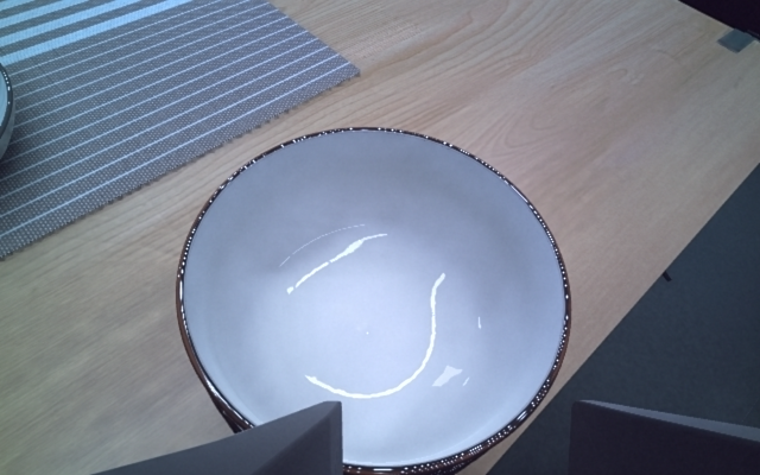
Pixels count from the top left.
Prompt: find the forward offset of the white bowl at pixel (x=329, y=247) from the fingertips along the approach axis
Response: About 0.129 metres

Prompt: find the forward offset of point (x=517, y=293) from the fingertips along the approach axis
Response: About 0.098 metres

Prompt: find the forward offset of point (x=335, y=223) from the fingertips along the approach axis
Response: About 0.131 metres

